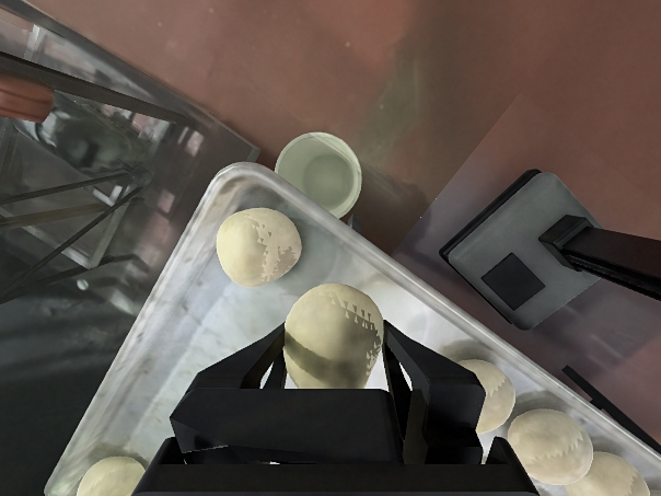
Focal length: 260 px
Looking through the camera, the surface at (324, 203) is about 119 cm away.
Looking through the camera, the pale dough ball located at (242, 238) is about 17 cm away.
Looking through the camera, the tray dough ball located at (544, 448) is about 21 cm away.
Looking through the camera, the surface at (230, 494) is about 6 cm away.
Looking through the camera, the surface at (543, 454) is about 21 cm away.
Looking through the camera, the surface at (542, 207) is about 92 cm away.
